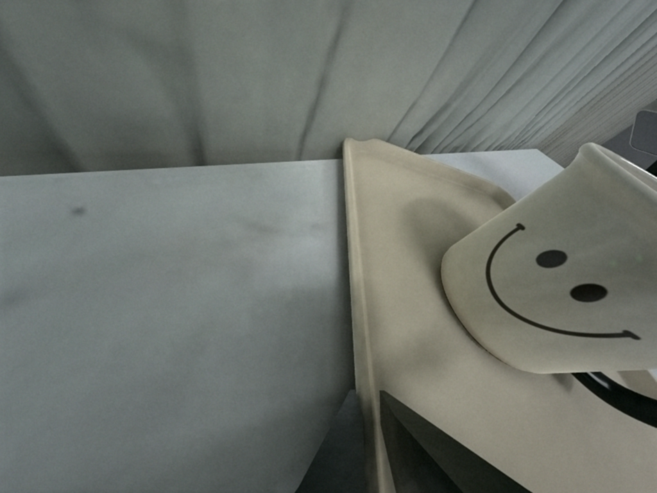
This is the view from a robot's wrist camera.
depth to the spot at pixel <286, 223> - 103 mm
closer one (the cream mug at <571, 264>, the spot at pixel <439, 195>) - The cream mug at <571, 264>
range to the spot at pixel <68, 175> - 80 mm
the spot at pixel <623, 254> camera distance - 54 mm
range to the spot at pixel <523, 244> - 75 mm
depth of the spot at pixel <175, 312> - 66 mm
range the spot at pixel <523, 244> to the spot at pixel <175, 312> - 128 mm
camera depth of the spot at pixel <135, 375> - 55 mm
